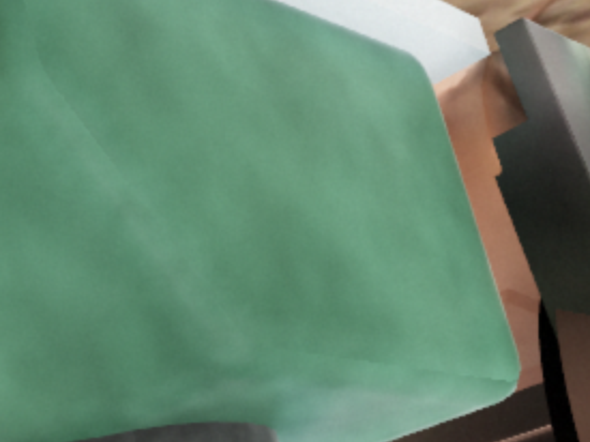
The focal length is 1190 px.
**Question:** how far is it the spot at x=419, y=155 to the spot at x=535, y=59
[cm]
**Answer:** 2.5 cm.

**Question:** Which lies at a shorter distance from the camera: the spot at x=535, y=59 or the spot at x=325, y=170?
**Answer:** The spot at x=325, y=170.

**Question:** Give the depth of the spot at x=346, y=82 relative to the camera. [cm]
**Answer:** 16.4 cm.

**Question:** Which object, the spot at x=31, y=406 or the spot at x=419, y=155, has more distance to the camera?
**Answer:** The spot at x=419, y=155.

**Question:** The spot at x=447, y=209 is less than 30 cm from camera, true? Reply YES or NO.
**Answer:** YES.

